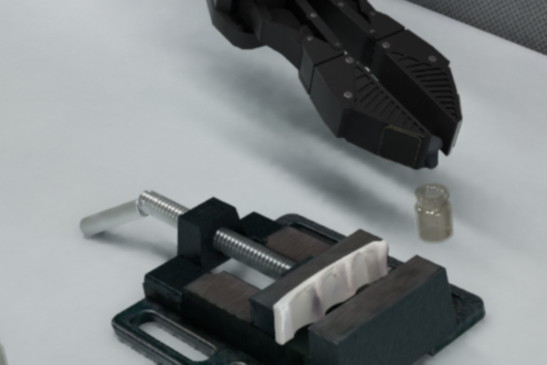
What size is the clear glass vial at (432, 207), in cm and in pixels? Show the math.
Physical span ~ 3.4 cm
Edges: (431, 183), (435, 243)
Span in pixels = sqrt((435 - 431)**2 + (243 - 183)**2) = 60 px
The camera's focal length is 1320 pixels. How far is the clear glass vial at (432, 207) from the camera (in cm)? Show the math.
Depth = focal length * physical span / span in pixels = 1320 * 3.4 / 60 = 74.8 cm
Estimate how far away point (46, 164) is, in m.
0.874
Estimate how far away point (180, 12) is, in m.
1.093
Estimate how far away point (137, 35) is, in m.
1.056
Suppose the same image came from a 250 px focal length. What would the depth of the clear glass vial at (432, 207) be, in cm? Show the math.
Depth = focal length * physical span / span in pixels = 250 * 3.4 / 60 = 14.2 cm
